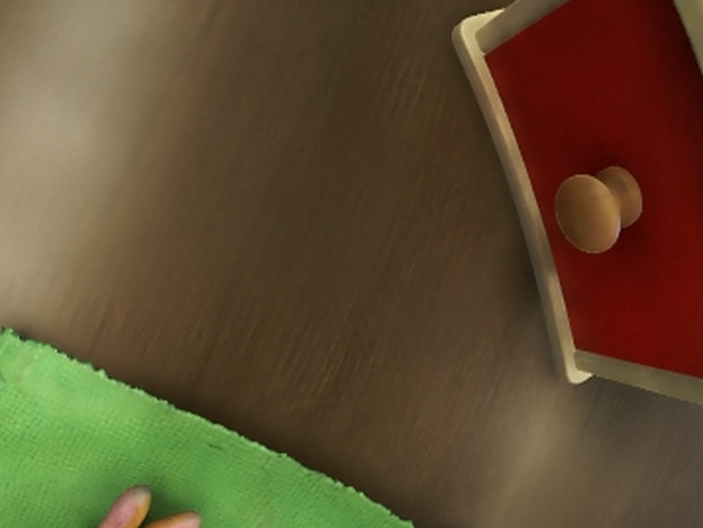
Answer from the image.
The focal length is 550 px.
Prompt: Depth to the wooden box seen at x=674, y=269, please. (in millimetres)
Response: approximately 145 millimetres

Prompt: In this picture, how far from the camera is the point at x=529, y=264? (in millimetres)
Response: approximately 210 millimetres

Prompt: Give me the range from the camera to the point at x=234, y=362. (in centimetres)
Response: approximately 17.6 centimetres

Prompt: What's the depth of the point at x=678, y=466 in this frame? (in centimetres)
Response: approximately 25.0 centimetres

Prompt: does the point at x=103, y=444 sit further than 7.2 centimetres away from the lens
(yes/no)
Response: yes

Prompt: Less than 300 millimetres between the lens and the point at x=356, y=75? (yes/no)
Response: yes

